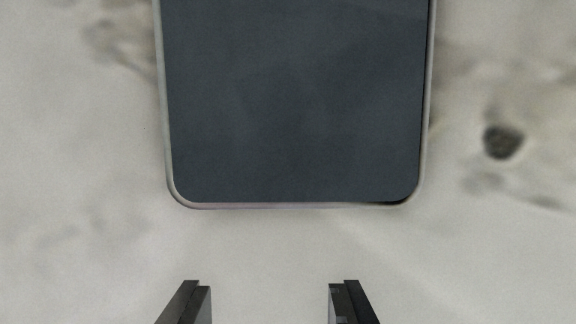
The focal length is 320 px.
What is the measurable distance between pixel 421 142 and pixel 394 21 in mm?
35

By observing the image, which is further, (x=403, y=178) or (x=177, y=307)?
(x=403, y=178)

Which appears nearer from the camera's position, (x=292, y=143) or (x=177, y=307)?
(x=177, y=307)

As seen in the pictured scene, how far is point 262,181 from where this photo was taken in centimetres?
9.6

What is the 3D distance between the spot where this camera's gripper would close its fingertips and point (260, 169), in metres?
0.04

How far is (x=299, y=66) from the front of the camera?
0.09m

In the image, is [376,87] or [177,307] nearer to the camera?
[177,307]

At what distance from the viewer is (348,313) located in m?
0.06

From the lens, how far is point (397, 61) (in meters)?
0.09

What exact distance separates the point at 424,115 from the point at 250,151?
0.05m

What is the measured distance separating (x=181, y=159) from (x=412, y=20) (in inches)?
3.02

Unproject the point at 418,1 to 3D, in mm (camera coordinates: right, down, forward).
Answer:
(36, -44, 87)

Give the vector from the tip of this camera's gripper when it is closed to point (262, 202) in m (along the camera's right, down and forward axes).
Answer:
(-0.004, -0.022, 0.020)

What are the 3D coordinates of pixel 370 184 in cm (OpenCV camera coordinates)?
(2.5, 0.7, 9.6)

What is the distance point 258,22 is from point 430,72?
0.164 feet

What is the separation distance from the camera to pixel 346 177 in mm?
96

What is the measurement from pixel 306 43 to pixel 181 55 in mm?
35

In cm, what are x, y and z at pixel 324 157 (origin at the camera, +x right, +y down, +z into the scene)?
(1.1, -0.1, 9.5)

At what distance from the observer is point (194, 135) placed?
94mm

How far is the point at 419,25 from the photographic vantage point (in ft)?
0.29

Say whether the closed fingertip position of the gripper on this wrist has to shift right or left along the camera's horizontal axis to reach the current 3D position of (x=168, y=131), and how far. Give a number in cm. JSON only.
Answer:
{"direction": "left", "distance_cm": 3.1}

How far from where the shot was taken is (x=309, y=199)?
0.319 feet

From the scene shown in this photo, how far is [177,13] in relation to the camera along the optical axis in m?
0.09
